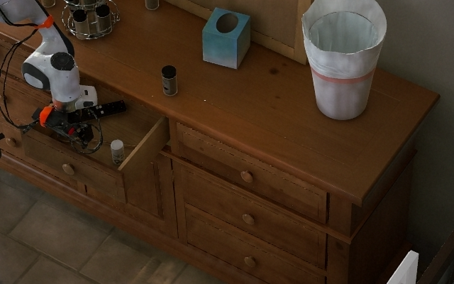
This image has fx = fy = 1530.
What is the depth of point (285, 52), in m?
4.70
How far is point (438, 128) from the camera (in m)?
4.77
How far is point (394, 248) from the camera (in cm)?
508.4
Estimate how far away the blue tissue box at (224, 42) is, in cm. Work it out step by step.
Actual span ~ 16.9 cm
Edge pixels: (219, 65), (233, 11)
Apparent span = sqrt((233 - 219)**2 + (65 - 11)**2) = 56 px
Depth = focal length * actual span / apparent span = 1530 * 16.9 / 56 = 461.7 cm
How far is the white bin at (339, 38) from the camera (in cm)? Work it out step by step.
Actual span ~ 19.4 cm
Edge pixels: (308, 59), (377, 59)
Apparent span = 377 - 308 = 69 px
Depth = focal length * actual span / apparent span = 1530 * 19.4 / 69 = 430.2 cm
